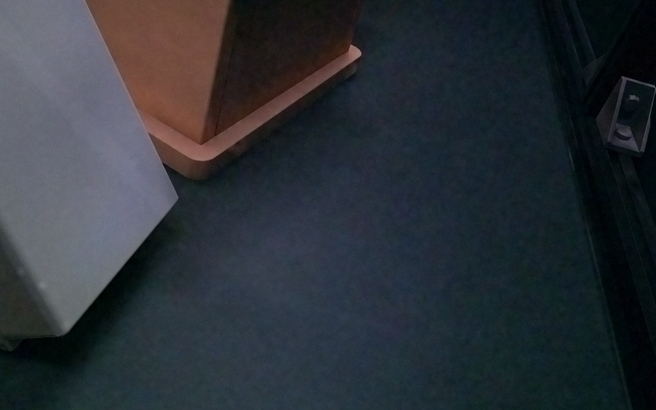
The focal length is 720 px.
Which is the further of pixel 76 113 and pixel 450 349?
pixel 450 349

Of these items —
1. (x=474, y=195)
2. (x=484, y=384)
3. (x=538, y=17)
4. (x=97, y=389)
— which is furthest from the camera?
(x=538, y=17)

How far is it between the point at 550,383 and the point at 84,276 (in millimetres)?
170

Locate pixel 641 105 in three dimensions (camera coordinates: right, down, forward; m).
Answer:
(0.162, -0.052, 0.384)

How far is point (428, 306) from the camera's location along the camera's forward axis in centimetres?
28.2

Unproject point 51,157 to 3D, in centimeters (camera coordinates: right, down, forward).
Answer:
(-7.9, -1.4, 19.9)

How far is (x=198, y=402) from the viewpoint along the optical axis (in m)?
0.223

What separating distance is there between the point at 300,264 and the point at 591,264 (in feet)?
0.452

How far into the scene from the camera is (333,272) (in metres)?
0.282

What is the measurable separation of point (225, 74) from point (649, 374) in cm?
19.4

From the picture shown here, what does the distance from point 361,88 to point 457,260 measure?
0.131 metres

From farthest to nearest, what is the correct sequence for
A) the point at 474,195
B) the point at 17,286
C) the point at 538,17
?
the point at 538,17, the point at 474,195, the point at 17,286

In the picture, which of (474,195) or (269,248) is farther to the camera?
(474,195)

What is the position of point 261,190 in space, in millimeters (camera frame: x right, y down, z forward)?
(-29, -6, 308)

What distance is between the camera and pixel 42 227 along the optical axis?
194 mm

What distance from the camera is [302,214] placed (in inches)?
11.95

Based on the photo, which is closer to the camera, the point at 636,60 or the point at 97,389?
the point at 97,389

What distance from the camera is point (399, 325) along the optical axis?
270 millimetres

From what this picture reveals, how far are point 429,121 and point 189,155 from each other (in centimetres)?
14.8

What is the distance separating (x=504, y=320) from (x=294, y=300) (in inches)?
3.33

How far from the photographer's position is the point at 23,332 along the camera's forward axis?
201 millimetres

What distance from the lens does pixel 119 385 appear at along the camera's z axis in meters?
0.219

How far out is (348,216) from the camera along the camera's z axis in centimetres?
31.1
